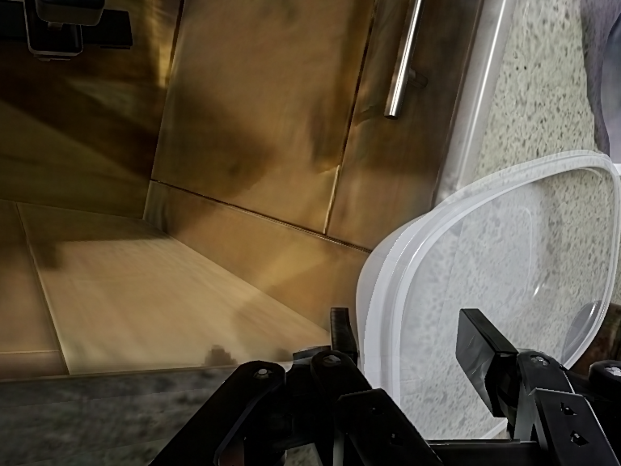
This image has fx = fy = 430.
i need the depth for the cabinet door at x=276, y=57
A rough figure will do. 0.53 m
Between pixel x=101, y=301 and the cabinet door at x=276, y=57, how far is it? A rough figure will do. 0.35 m
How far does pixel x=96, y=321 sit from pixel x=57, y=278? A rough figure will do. 0.11 m
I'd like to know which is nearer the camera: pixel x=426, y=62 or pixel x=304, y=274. pixel x=426, y=62
